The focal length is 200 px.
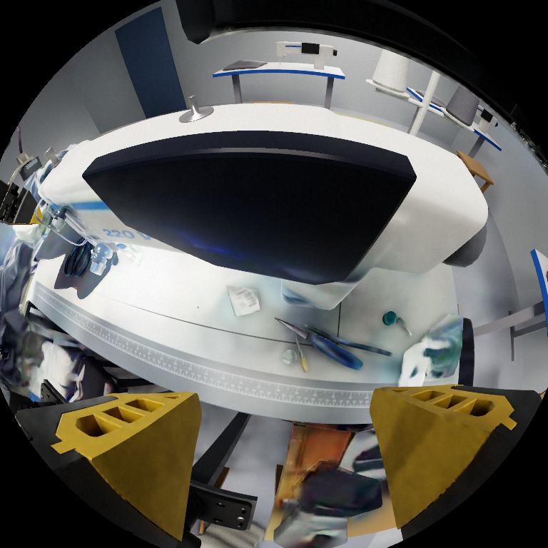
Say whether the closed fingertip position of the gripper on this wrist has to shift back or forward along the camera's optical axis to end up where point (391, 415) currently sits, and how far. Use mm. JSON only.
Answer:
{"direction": "back", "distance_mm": 18}

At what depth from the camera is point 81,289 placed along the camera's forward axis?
30.0 cm

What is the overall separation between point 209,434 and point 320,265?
106.6 cm

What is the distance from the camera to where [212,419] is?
78.4 centimetres

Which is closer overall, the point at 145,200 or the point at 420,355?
the point at 145,200

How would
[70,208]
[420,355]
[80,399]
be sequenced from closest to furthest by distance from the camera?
[70,208]
[420,355]
[80,399]

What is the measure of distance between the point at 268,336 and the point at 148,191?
0.771 feet

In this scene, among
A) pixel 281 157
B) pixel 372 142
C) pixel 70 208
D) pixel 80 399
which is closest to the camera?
pixel 281 157

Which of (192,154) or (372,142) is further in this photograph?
(372,142)

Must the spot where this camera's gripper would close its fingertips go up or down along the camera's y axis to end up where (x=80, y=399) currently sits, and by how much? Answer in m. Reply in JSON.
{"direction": "down", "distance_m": 0.404}

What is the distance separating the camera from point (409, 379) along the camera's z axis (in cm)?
22.4

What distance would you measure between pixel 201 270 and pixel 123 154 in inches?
10.08

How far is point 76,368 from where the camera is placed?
0.448 meters

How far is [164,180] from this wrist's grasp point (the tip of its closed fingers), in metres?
0.109

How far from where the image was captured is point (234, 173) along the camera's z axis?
68 millimetres

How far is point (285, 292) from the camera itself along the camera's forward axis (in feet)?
0.814

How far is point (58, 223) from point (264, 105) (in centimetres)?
21.6

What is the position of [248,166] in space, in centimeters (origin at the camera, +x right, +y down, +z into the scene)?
(-0.9, -3.7, 6.4)

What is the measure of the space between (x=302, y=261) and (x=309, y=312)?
0.576ft

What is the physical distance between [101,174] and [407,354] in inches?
14.78

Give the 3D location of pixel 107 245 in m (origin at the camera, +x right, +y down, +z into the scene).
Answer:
(-0.219, -0.038, 0.204)

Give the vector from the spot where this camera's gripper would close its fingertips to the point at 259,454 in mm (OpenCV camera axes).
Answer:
(-76, 808, 636)

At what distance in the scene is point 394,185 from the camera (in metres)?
0.058

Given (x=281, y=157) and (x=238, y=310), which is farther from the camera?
(x=238, y=310)

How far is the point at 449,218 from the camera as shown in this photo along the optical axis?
0.279 ft

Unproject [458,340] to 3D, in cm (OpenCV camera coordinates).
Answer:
(30.1, 10.9, 22.4)

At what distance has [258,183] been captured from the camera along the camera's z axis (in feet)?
0.233
